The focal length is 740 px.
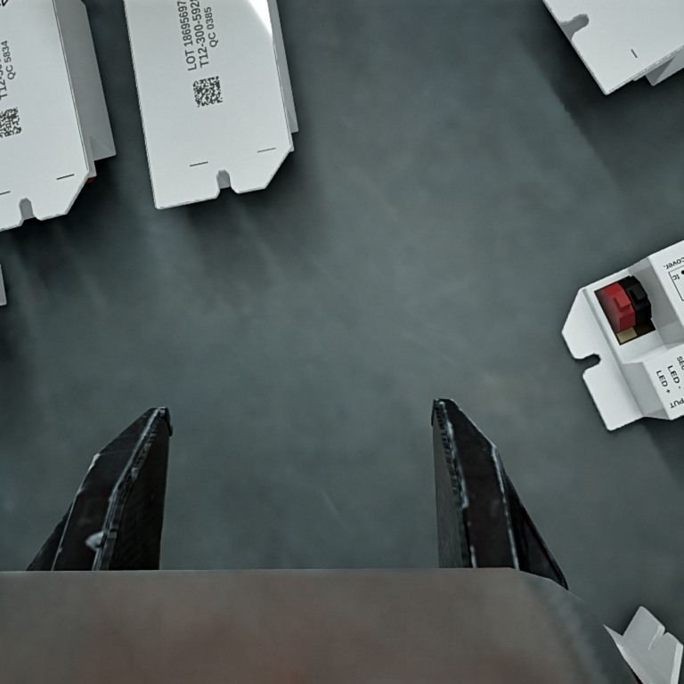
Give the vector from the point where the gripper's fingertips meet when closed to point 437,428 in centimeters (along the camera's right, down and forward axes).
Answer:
(2.5, 0.3, -1.0)

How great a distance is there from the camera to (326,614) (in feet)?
0.10

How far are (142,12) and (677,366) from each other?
17.2 centimetres

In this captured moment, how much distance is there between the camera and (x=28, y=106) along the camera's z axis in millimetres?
208

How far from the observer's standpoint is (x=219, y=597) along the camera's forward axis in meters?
0.03

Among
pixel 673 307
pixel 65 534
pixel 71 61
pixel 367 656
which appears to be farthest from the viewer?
pixel 71 61

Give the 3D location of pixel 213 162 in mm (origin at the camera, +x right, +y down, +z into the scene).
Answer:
(-35, -49, 202)

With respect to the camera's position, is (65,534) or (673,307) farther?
(673,307)

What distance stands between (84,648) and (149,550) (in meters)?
0.10

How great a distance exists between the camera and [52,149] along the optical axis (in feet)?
0.68

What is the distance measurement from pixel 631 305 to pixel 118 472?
0.466 ft

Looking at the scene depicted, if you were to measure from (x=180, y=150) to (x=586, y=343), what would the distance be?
0.13m

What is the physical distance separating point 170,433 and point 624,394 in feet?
0.43

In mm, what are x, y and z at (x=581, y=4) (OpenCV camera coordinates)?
(62, -88, 193)

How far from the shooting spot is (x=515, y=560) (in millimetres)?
101

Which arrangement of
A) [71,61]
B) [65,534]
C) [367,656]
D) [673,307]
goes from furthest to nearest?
[71,61] > [673,307] > [65,534] > [367,656]

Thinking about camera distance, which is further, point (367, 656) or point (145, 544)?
point (145, 544)

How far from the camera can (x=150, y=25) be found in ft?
0.68

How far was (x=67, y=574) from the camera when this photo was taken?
0.03 m

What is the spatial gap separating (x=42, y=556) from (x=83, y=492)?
0.036ft

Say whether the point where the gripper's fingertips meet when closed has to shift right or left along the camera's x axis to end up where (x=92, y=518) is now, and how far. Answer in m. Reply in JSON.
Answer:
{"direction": "left", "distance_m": 0.028}

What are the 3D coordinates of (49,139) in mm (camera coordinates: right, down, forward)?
(-82, -57, 207)

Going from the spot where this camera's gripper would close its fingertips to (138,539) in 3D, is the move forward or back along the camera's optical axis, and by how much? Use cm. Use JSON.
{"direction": "back", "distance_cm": 2.2}

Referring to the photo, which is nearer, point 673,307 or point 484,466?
point 484,466

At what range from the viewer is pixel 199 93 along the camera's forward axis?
0.667ft

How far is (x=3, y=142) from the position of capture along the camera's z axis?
20.8cm

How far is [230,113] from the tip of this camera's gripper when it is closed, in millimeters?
99
